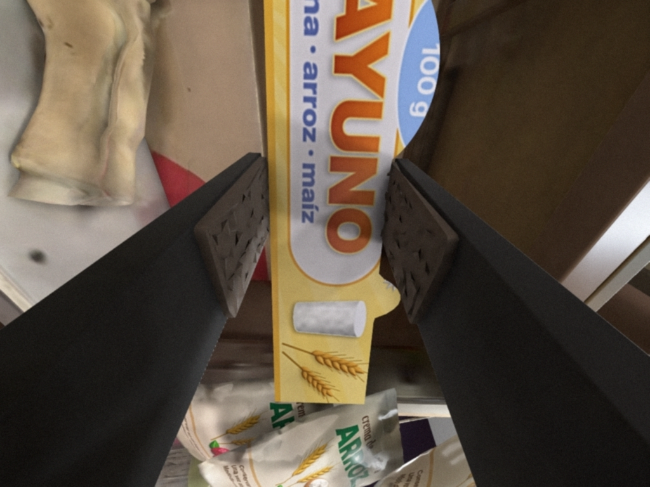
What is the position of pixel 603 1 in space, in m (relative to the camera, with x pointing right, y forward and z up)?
(0.154, 0.123, 0.134)

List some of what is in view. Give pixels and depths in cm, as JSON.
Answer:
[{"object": "long yellow packaging", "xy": [358, 122], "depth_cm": 6.8}]

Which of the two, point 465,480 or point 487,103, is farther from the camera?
point 487,103

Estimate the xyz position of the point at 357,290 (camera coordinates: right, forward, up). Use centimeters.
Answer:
(1.2, 8.3, -1.8)

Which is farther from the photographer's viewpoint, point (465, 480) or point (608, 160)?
point (465, 480)

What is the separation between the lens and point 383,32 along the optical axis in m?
0.062

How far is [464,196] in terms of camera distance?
9.29 inches

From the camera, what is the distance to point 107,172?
15.2 centimetres

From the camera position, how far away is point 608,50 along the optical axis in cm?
12.0

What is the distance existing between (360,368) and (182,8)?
0.260m

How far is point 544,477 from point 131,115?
0.739 ft

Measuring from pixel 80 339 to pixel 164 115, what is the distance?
0.811 ft

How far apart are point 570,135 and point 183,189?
0.317 meters

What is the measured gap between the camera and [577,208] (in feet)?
0.363

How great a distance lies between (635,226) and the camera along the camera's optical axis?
0.324 feet

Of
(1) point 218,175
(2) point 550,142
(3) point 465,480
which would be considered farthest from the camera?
(2) point 550,142

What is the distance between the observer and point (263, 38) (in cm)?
20.0

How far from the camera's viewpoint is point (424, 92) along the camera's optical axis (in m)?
0.066
